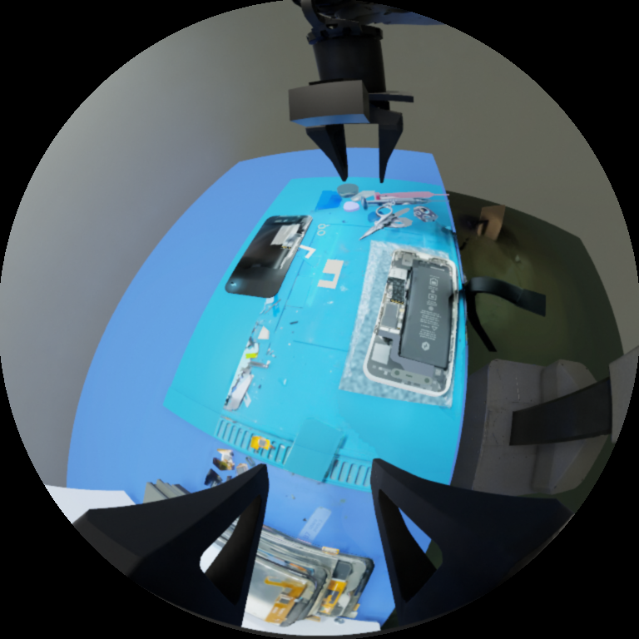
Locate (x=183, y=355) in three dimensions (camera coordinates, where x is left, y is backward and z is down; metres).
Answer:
(0.153, -0.215, 0.041)

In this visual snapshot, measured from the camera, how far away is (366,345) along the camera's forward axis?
18.4 cm

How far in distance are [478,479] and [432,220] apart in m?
0.756

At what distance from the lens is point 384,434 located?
0.487ft

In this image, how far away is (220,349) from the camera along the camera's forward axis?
0.692 feet

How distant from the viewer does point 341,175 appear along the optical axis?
0.199 meters

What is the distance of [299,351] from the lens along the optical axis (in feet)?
0.640

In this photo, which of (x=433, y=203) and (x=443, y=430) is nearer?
(x=443, y=430)

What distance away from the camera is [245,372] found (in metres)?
0.194

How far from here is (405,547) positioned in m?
0.042

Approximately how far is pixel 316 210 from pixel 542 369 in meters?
0.982

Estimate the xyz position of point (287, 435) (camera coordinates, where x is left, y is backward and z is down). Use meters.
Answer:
(0.026, -0.160, 0.093)

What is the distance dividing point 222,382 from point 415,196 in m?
0.350

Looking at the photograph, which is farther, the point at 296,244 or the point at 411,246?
the point at 296,244

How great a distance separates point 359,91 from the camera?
69 mm

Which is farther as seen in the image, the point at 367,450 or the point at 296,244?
the point at 296,244

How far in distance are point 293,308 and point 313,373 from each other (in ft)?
0.232
